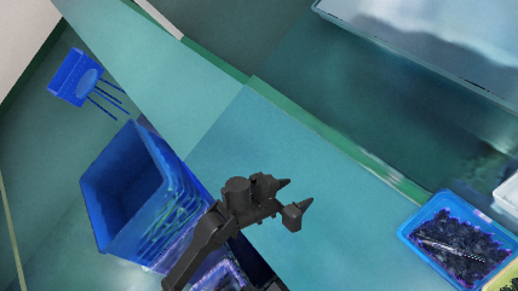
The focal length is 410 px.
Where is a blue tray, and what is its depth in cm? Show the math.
Position in the image: (483, 220)
Opposite edges: (434, 269), (483, 213)
Size in pixels = √((483 - 434)² + (269 - 213)²) = 74 px
True size ≈ 17.7 cm
Distance from the camera = focal length × true size / size in pixels = 410 × 17.7 / 74 = 98.1 cm
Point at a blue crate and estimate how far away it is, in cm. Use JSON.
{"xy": [149, 181], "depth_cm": 230.7}
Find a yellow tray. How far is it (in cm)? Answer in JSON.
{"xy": [491, 285], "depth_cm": 92.7}
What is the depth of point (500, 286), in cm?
93.1
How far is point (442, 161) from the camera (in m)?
1.13
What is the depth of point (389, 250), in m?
1.12
